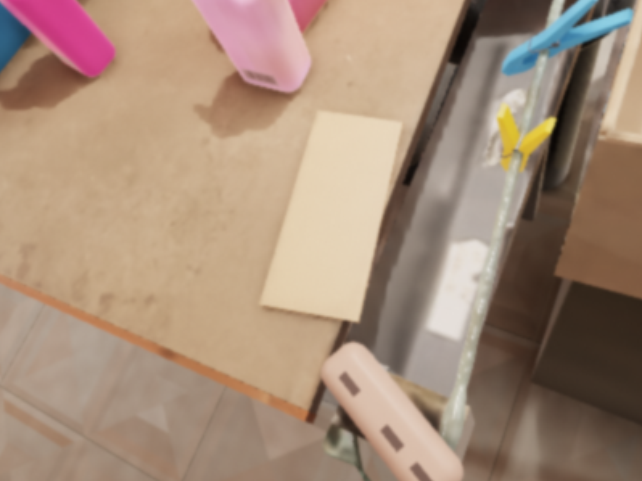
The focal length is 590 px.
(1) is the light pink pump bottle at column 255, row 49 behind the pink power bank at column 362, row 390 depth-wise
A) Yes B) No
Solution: A) Yes
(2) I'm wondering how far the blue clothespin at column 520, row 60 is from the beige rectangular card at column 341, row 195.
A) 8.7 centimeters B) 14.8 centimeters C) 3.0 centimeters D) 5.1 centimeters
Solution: B) 14.8 centimeters
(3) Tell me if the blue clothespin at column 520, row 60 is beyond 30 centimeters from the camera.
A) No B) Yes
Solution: B) Yes
